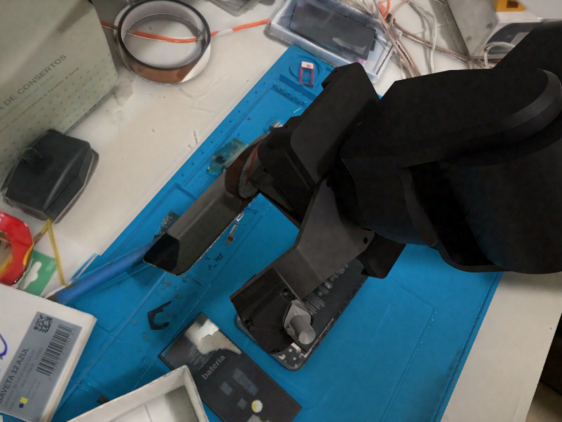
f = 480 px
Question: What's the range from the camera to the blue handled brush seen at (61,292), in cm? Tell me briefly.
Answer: 36 cm from the camera.

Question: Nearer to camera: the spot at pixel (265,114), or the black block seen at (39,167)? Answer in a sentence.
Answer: The black block seen at (39,167) is the nearer one.

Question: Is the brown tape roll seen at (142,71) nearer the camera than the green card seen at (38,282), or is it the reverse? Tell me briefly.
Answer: Should be the green card.

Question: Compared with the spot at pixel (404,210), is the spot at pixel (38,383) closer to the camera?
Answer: No.

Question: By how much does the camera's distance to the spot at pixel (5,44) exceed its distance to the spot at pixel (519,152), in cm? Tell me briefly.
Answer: Just about 19 cm.

